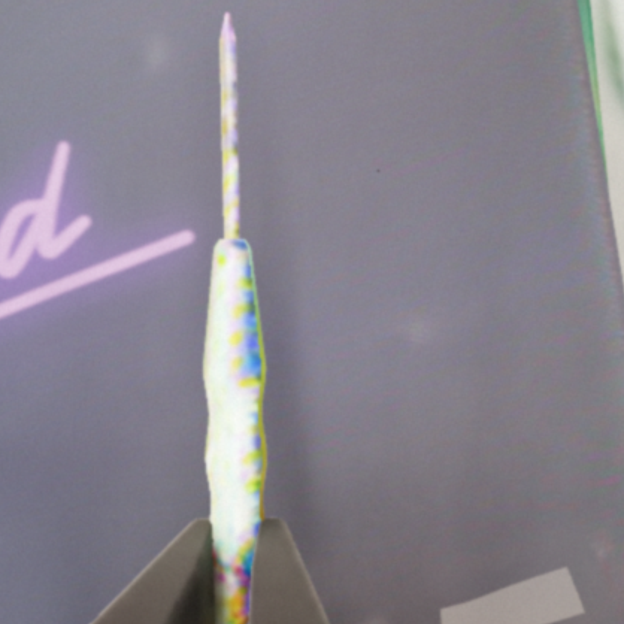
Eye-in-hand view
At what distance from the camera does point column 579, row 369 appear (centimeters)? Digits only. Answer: 14.7
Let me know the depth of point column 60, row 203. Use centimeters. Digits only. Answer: 14.1
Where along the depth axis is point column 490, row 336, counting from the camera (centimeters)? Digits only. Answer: 14.6
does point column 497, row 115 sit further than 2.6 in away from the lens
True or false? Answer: True.
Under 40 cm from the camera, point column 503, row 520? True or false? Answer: True.
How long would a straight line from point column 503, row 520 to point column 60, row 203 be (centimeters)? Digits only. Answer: 11.9
